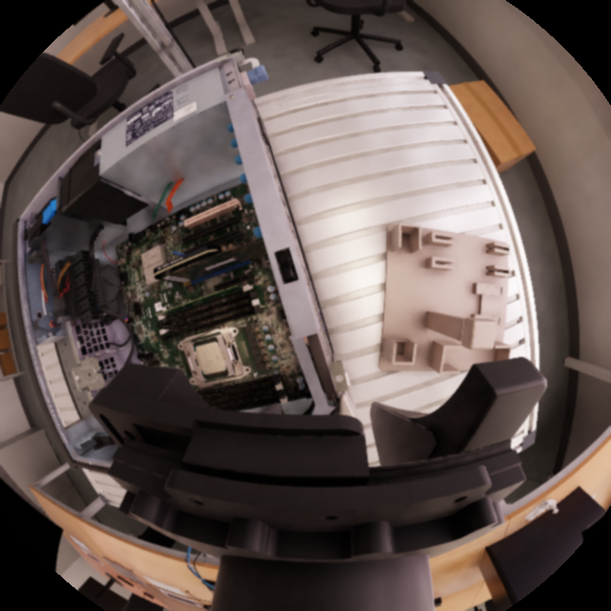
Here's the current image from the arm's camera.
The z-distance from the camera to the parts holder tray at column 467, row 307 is 32.2 centimeters.
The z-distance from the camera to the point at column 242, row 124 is 16.5 centimeters.
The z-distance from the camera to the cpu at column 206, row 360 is 32.9 centimeters.
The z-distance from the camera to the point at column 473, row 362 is 32.5 centimeters.
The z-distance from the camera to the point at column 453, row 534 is 2.6 centimeters.
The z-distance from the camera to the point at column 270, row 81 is 110.4 centimeters.
